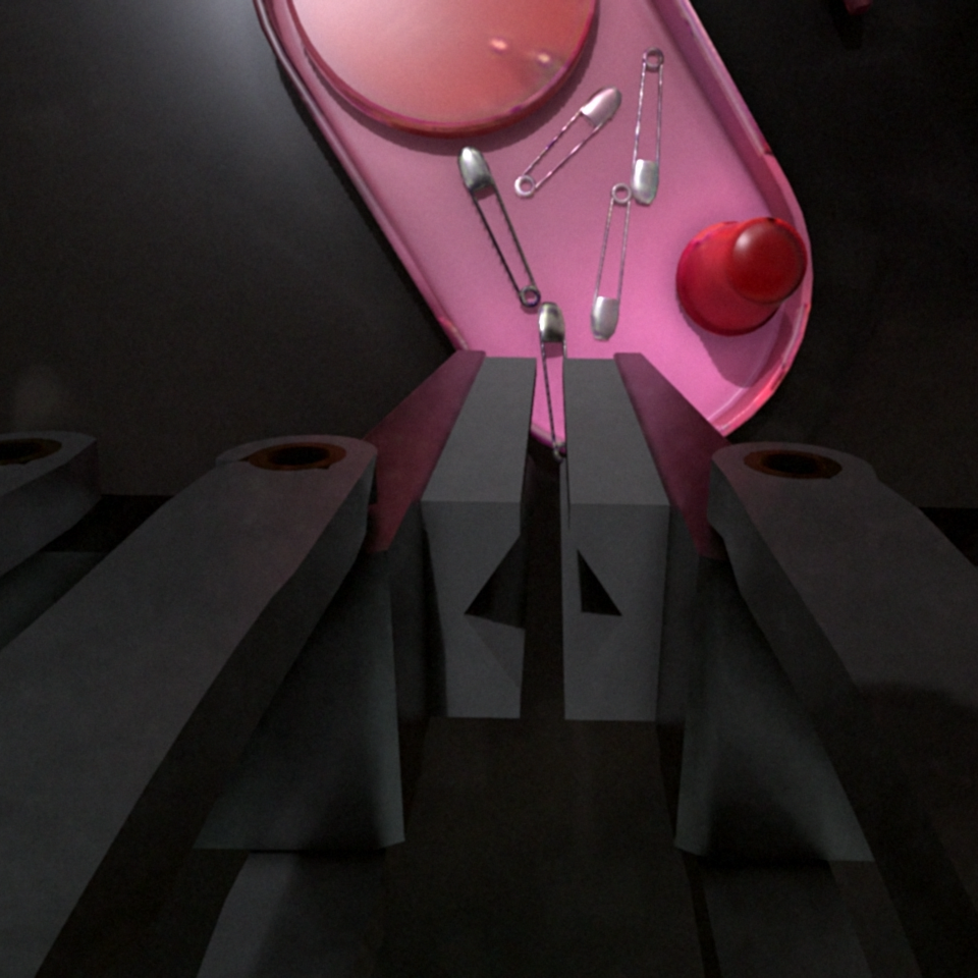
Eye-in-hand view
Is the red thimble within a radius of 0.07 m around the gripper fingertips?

yes

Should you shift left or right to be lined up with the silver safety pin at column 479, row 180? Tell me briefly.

Looks like left.

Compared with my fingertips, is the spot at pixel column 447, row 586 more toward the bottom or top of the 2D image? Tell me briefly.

The spot at pixel column 447, row 586 is nearer the bottom of the 2D image than the fingertips.

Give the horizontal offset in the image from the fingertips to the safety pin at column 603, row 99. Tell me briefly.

Just about 0.009 m to the right.

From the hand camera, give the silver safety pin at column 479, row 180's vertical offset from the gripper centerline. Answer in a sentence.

Jog 0.035 m up.

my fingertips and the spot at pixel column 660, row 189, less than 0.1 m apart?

yes

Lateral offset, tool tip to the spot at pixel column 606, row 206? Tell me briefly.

Best guess: 0.010 m to the right.

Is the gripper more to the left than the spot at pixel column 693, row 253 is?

yes

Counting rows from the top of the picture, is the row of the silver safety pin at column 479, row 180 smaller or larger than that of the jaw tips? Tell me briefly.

The row number is smaller for the silver safety pin at column 479, row 180.

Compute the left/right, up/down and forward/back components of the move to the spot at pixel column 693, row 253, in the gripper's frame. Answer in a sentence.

It's 0.025 m to the right, 0.023 m up and 0.033 m forward.

